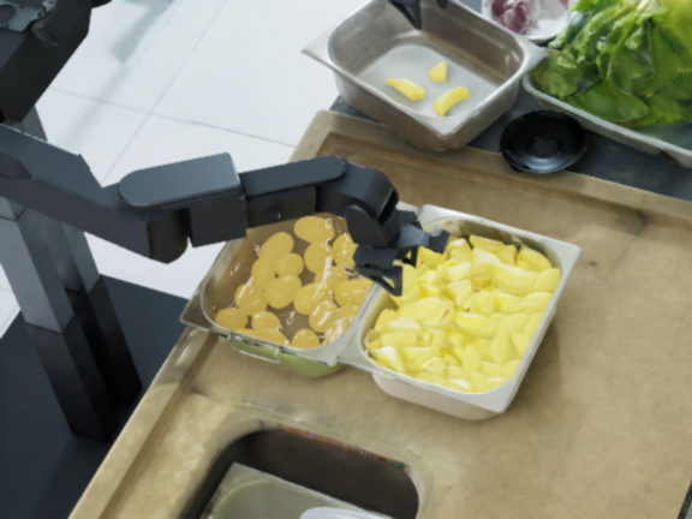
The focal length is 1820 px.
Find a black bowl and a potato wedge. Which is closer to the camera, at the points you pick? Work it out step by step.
Black bowl: at (543, 144), depth ≈ 302.8 cm
Potato wedge: at (415, 308), depth ≈ 273.4 cm
Comparison: 273.4 < 302.8
Answer: potato wedge
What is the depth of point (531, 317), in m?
2.722
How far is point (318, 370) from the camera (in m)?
2.751
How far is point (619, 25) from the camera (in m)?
3.026
